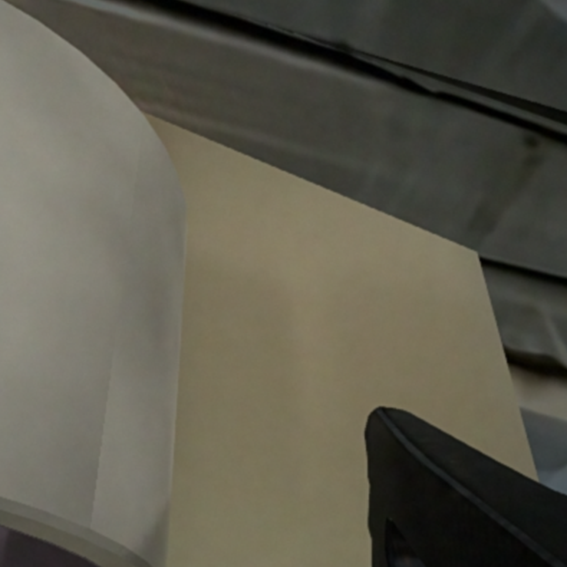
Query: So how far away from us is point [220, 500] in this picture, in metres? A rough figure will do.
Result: 0.13 metres
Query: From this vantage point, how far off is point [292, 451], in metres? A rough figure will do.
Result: 0.14 metres
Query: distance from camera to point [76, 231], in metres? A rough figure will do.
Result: 0.06 metres
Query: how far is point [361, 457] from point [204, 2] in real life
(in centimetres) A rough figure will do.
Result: 41 centimetres
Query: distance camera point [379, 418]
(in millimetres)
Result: 86 millimetres
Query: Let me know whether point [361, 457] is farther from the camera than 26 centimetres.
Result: no
